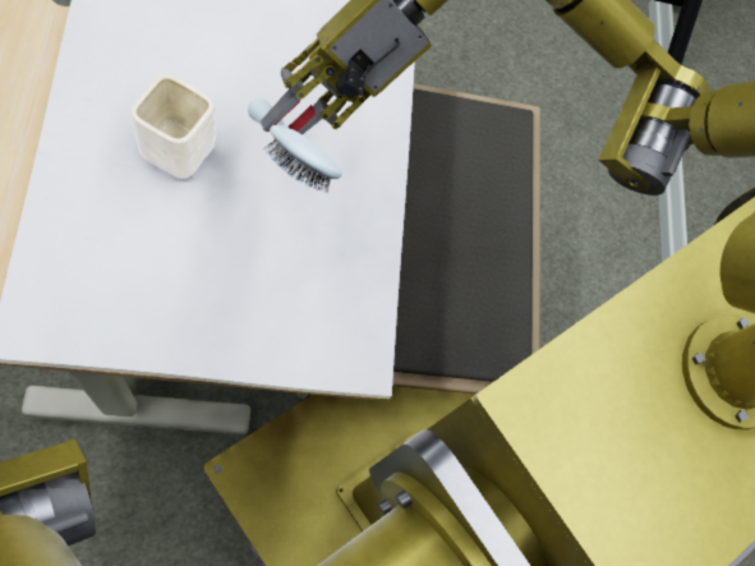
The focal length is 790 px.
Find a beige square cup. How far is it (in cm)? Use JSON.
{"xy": [189, 116], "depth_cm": 107.1}
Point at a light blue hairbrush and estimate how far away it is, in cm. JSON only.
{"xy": [307, 155], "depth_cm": 85.2}
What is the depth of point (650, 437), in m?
0.460
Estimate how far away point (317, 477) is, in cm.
138.5
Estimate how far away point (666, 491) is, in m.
0.452
